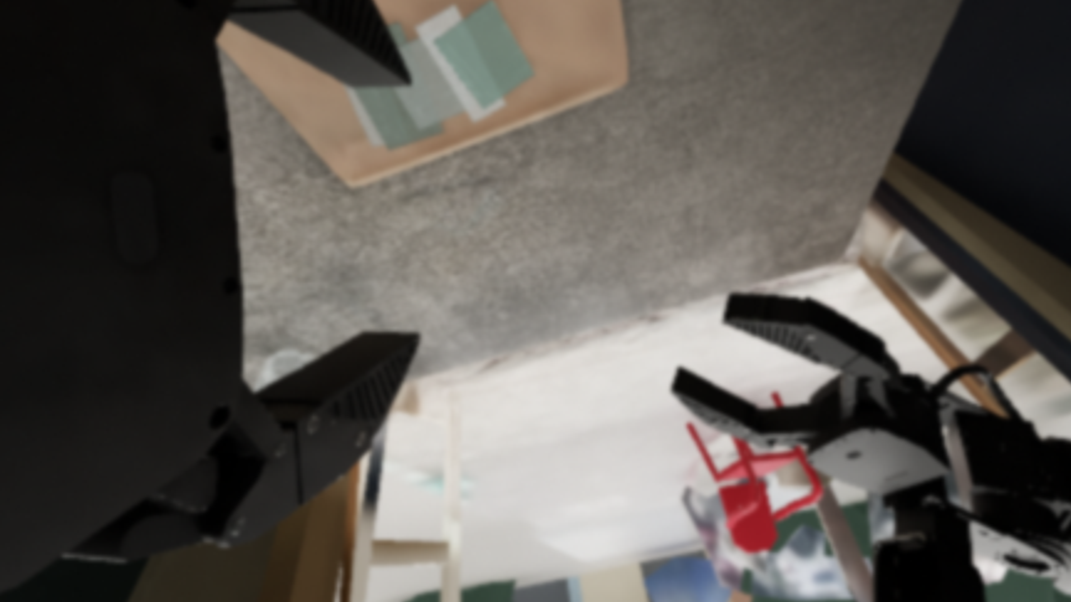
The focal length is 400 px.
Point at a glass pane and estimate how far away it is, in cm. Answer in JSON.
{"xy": [489, 58], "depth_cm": 26.1}
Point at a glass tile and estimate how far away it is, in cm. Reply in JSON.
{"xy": [432, 105], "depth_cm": 27.7}
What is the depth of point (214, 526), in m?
0.085
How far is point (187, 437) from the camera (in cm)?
6.2
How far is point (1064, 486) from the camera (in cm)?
25.9
